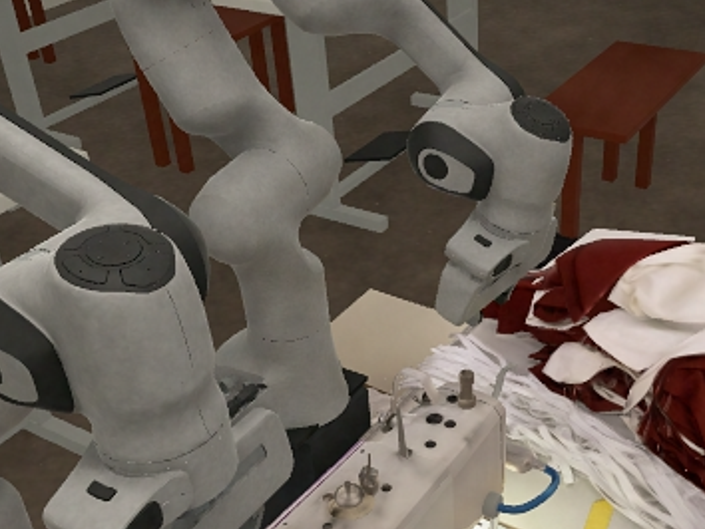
[request] Distance from the yellow tape strip seen at [602, 514] to the point at [524, 243]?
A) 23.1 centimetres
B) 52.3 centimetres
C) 34.8 centimetres
D) 15.3 centimetres
[reply] C)
[request] i need the depth for the machine lamp seen at [494, 508]
A) 102.2 centimetres
B) 60.2 centimetres
[reply] A)
[request] In this picture, how far from the camera is the yellow tape strip seen at [602, 514]?
A) 11.1 centimetres
B) 53.6 centimetres
C) 24.4 centimetres
D) 117.8 centimetres
[reply] D)
[request] Depth reading at the point at [397, 4]?
A) 56.2 centimetres
B) 112.5 centimetres
C) 79.5 centimetres
[reply] B)
[request] Looking at this photo, what's the depth of the point at [702, 452]?
A) 227.9 centimetres
B) 60.5 centimetres
C) 31.2 centimetres
D) 117.4 centimetres
[reply] D)
[request] What's the distance to the point at [433, 20] from the camera position?
A) 193.2 centimetres
B) 115.3 centimetres
[reply] B)
[request] Depth of the point at [323, 364] from the viewer?
A) 65.3 centimetres
B) 31.7 centimetres
C) 134.4 centimetres
[reply] C)
